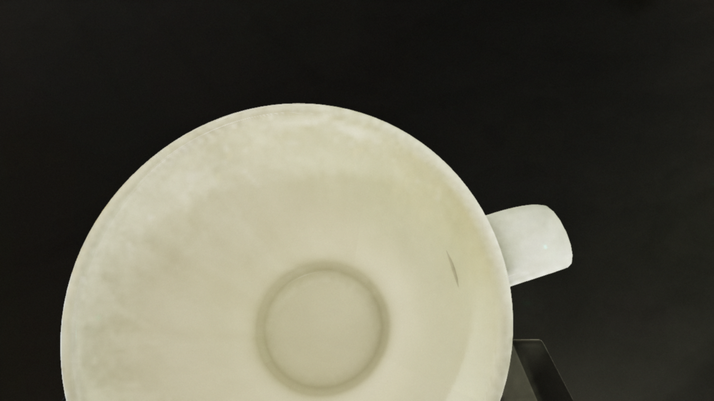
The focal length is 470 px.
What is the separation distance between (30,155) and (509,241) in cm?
20.9

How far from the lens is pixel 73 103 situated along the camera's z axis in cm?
21.8

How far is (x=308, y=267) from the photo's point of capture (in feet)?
0.629

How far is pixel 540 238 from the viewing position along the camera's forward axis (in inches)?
4.36

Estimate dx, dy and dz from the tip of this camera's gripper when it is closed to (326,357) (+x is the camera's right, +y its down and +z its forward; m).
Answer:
(-0.004, 0.026, 0.060)

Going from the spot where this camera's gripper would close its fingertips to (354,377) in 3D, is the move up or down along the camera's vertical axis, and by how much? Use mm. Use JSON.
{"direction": "down", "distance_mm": 33}

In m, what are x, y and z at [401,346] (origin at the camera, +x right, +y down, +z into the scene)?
(0.015, 0.050, 0.161)

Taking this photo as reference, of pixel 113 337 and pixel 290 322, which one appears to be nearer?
pixel 113 337

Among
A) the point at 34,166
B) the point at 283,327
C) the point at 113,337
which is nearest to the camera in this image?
the point at 113,337

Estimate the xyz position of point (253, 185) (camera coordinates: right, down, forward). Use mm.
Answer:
(-27, -4, 123)

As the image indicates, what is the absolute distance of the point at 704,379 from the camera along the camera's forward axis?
0.187 m

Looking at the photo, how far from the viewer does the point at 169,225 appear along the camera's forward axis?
0.110 m

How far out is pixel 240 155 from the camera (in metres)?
0.108

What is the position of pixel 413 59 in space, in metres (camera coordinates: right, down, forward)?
(0.027, -0.068, 0.227)

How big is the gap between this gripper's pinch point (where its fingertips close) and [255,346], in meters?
0.067

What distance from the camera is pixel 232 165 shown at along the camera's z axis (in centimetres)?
11.0

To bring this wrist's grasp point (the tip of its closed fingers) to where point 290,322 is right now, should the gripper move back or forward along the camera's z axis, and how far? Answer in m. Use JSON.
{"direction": "forward", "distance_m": 0.063}

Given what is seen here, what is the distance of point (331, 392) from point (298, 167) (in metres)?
0.099

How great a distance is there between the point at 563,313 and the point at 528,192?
0.053 metres

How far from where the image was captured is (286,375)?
18.2cm

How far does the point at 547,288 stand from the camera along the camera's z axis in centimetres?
19.7

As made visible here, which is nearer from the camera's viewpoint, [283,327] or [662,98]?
[283,327]

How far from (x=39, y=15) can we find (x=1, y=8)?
2.0 cm

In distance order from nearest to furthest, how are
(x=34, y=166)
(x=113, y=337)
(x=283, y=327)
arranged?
1. (x=113, y=337)
2. (x=283, y=327)
3. (x=34, y=166)

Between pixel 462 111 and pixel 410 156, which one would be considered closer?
pixel 410 156

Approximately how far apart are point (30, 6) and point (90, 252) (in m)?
0.209

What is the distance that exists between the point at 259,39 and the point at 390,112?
7.4cm
